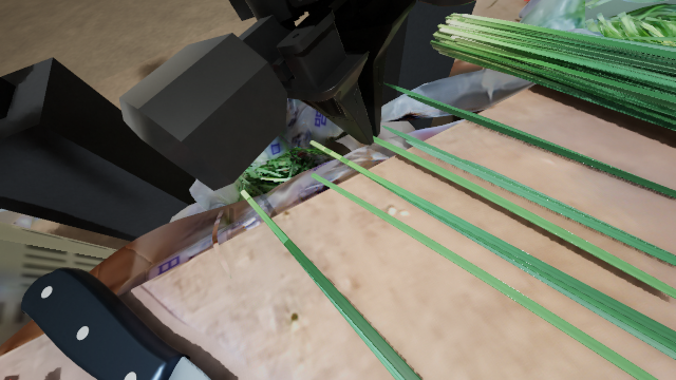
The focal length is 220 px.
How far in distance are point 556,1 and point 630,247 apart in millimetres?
354

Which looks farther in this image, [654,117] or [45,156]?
[45,156]

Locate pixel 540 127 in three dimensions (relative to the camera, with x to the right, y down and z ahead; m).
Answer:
(0.151, -0.047, 0.167)

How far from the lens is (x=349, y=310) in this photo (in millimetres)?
126

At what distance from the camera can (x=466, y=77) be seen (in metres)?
0.258

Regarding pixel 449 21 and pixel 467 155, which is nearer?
pixel 467 155

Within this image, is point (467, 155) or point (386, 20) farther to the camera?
point (467, 155)

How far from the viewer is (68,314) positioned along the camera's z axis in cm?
12.8

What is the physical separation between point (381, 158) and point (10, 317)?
1.423ft

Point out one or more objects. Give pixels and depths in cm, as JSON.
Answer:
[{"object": "steel cleaver", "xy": [109, 328], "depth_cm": 12.2}, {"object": "green leaf", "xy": [427, 165], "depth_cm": 14.9}, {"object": "green onion stalk", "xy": [525, 261], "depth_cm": 12.7}, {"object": "wooden cutting board", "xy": [418, 288], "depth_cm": 12.9}]

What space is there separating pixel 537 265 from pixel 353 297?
4.11 inches

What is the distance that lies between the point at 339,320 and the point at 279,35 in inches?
5.64

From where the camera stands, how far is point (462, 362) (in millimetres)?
113

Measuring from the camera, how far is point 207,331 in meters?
0.132

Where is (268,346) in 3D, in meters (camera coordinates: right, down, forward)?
(-0.039, 0.087, 0.125)

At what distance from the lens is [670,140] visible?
15.1 cm

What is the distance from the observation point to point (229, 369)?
0.401ft

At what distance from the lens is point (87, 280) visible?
0.463ft
